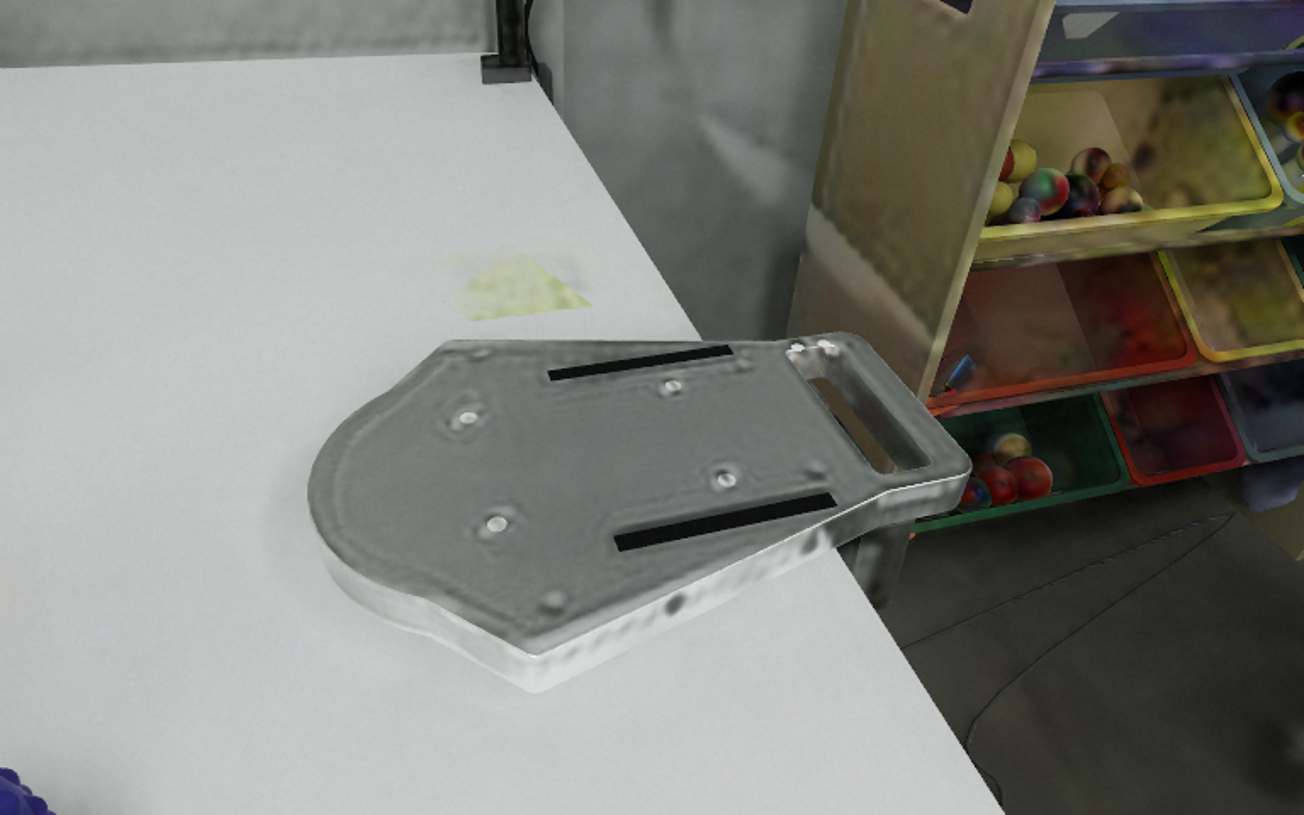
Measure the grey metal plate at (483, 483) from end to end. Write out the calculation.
Real size ≈ 27.3 cm
Endpoints: (310, 520), (953, 508)
Apparent size = √((953 - 310)² + (520 - 508)²) = 643 px
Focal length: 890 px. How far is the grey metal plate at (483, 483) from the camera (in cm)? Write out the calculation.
Depth = focal length × real size / apparent size = 890 × 27.3 / 643 = 37.8 cm
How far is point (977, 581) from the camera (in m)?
1.353
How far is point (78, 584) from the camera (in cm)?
34.2
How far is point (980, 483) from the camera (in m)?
1.156
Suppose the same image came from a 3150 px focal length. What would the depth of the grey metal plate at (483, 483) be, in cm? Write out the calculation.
Depth = focal length × real size / apparent size = 3150 × 27.3 / 643 = 133.7 cm
